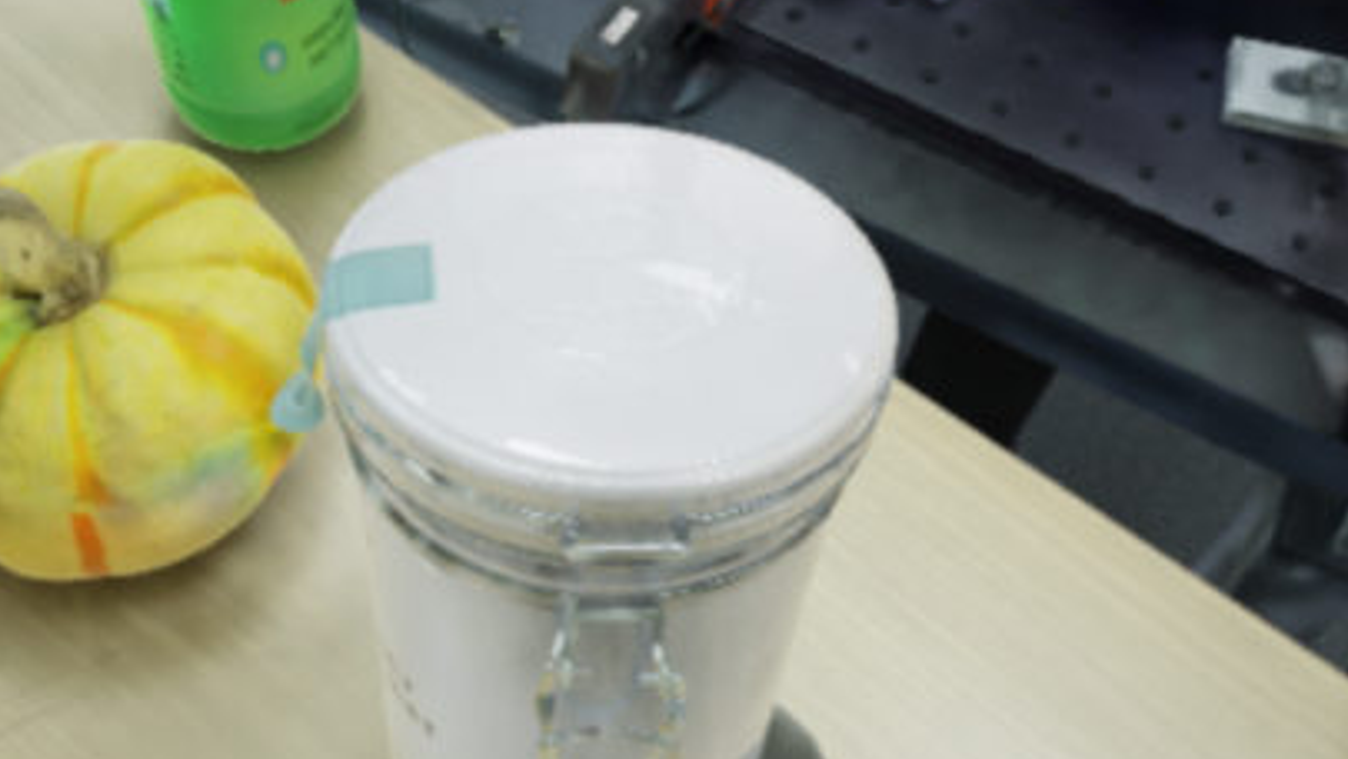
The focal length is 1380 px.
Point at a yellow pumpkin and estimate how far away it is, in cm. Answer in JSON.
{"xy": [128, 394], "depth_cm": 34.1}
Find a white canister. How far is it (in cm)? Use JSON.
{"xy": [597, 654], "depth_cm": 23.1}
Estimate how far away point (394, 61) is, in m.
0.485
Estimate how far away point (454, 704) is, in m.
0.258
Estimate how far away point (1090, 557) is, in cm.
39.7
